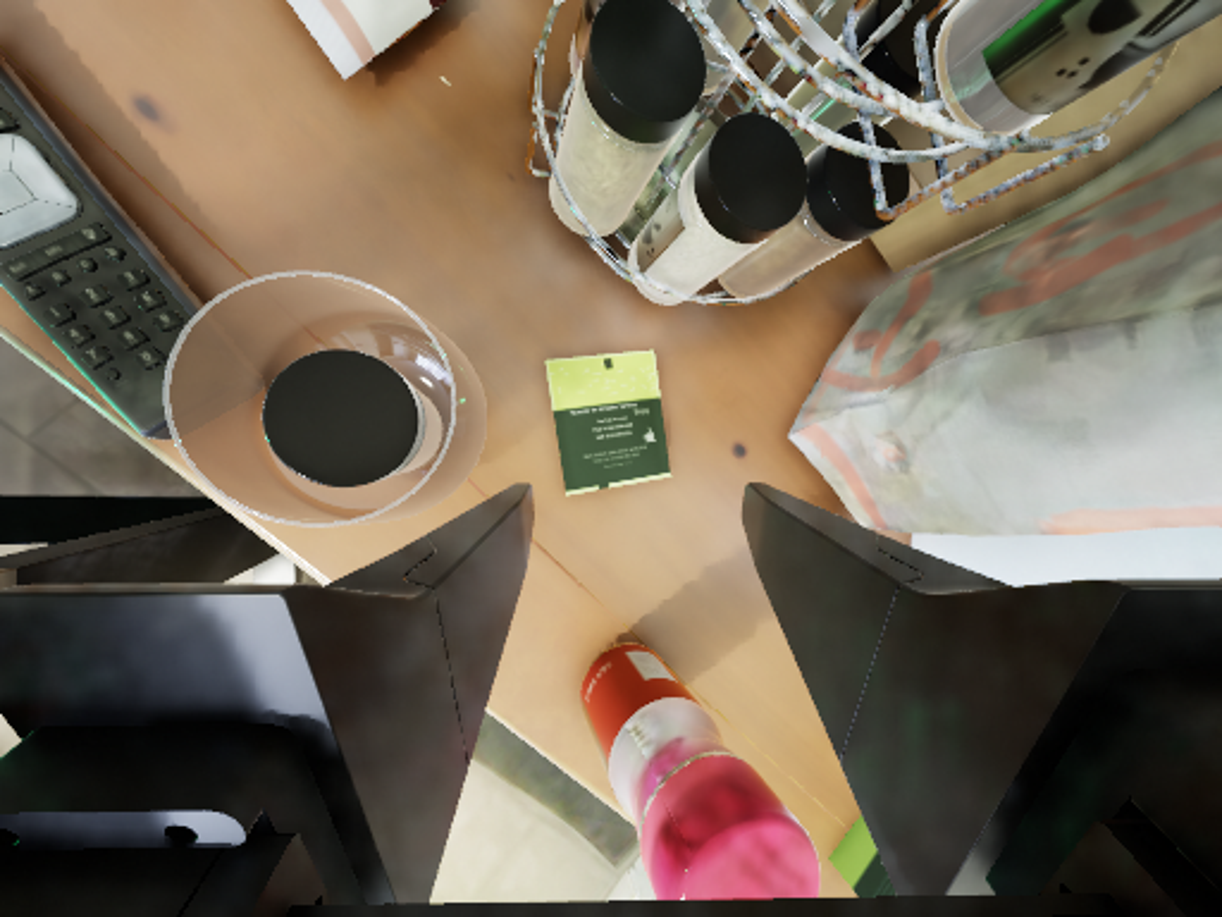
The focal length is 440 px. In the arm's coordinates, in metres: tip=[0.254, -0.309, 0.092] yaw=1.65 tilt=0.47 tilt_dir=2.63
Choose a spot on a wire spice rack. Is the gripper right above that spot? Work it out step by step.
Wire spice rack: pixel (791, 8)
Going straight down, the gripper lands at: (551, 471)
Offset right in the image ≈ 0.022 m
Offset up in the image ≈ 0.101 m
Image right, in the arm's axes = (cos(yaw), sin(yaw)) = (cos(1.65), sin(1.65)) = (-0.079, 0.997)
Image up, in the arm's axes = (-sin(yaw), cos(yaw)) = (-0.997, -0.079)
Move = offset right × image right + offset up × image up = 0.022 × (-0.079, 0.997) + 0.101 × (-0.997, -0.079) = (-0.102, 0.014) m
Target = tip + move = (0.254, -0.309) + (-0.102, 0.014) = (0.152, -0.295) m
Distance to move = √((-0.102)² + 0.014²) = 0.103 m
Lined up (within 0.02 m)? 0.103 ≥ 0.02, so no
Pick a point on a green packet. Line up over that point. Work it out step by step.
Green packet: pixel (624, 442)
Going straight down, the gripper lands at: (551, 471)
Offset right in the image ≈ 0.041 m
Offset up in the image ≈ 0.016 m
Image right, in the arm's axes = (cos(yaw), sin(yaw)) = (cos(1.65), sin(1.65)) = (-0.079, 0.997)
Image up, in the arm's axes = (-sin(yaw), cos(yaw)) = (-0.997, -0.079)
Move = offset right × image right + offset up × image up = 0.041 × (-0.079, 0.997) + 0.016 × (-0.997, -0.079) = (-0.019, 0.040) m
Target = tip + move = (0.254, -0.309) + (-0.019, 0.040) = (0.235, -0.269) m
Distance to move = √((-0.019)² + 0.040²) = 0.044 m
Already lined up (within 0.02 m)? 0.044 ≥ 0.02, so no
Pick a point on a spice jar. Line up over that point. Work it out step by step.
Spice jar: pixel (588, 163)
Going straight down, the gripper lands at: (551, 471)
Offset right in the image ≈ 0.005 m
Offset up in the image ≈ 0.130 m
Image right, in the arm's axes = (cos(yaw), sin(yaw)) = (cos(1.65), sin(1.65)) = (-0.079, 0.997)
Image up, in the arm's axes = (-sin(yaw), cos(yaw)) = (-0.997, -0.079)
Move = offset right × image right + offset up × image up = 0.005 × (-0.079, 0.997) + 0.130 × (-0.997, -0.079) = (-0.130, -0.005) m
Target = tip + move = (0.254, -0.309) + (-0.130, -0.005) = (0.124, -0.314) m
Distance to move = √((-0.130)² + (-0.005)²) = 0.130 m
Already lined up (within 0.02 m)? 0.130 ≥ 0.02, so no
